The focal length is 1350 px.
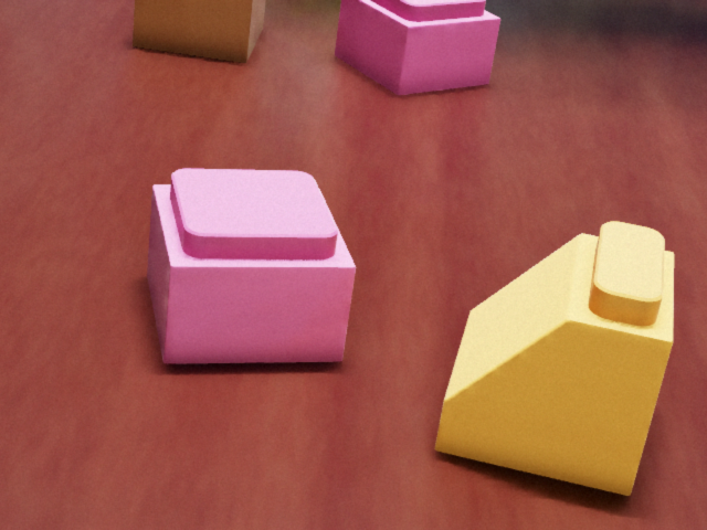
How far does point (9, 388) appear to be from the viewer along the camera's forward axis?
21.9 cm

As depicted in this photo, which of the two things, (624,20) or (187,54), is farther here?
(624,20)

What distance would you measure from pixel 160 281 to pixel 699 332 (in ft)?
0.348

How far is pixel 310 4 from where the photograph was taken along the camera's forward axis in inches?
16.60

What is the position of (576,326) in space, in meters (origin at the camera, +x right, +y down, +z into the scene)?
(0.033, 0.009, 0.203)

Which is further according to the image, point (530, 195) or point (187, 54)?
point (187, 54)

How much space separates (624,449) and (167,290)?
0.079 metres

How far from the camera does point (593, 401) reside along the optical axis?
0.208m

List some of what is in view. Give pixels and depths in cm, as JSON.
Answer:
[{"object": "pink brick", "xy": [233, 248], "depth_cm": 22.6}, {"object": "yellow sloped brick", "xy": [577, 330], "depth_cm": 20.3}]

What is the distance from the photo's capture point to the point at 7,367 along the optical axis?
0.224 meters

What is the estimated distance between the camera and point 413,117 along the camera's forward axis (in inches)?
13.68

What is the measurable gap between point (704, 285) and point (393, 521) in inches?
4.40

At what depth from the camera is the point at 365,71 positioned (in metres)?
0.371

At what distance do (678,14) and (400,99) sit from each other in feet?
0.495

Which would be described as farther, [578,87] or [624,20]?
[624,20]

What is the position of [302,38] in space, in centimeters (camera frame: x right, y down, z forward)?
(-1.5, -6.6, 39.2)

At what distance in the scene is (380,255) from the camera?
10.90 inches

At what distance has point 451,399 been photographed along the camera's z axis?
0.700ft
